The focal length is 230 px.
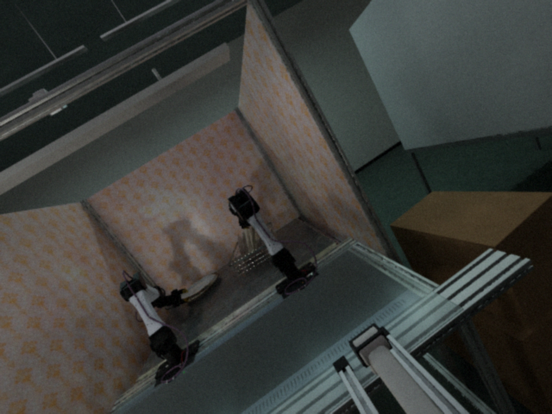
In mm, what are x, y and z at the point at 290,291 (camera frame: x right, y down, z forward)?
(60, 357, 959)

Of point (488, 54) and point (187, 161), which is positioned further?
point (187, 161)

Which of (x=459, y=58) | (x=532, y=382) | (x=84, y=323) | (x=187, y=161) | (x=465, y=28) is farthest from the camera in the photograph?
(x=187, y=161)

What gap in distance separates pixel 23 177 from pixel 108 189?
1.023 meters

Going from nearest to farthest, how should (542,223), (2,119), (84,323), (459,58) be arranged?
(2,119), (542,223), (84,323), (459,58)

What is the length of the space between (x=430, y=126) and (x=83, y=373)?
2.334 meters

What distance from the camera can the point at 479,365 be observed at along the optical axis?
24.48 inches

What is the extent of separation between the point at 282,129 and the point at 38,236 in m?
1.274

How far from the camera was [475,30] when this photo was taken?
1090 millimetres

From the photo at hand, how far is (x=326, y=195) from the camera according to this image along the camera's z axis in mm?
1048

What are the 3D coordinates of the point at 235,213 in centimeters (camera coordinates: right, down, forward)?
(-22.5, 3.6, 125.4)

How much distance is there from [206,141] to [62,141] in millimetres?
1073

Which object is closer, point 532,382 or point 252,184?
point 532,382

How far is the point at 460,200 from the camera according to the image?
89.1 cm

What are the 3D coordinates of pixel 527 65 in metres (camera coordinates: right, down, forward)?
(1.108, -0.622, 1.006)

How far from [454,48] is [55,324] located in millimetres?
2288

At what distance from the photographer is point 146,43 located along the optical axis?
61.2 centimetres

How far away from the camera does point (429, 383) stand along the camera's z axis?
423mm

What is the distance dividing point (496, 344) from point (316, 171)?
0.892m

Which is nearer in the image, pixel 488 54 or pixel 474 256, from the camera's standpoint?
pixel 474 256

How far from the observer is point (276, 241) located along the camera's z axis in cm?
100.3

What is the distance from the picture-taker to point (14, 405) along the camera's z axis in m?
0.698

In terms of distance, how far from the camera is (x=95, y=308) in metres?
1.146
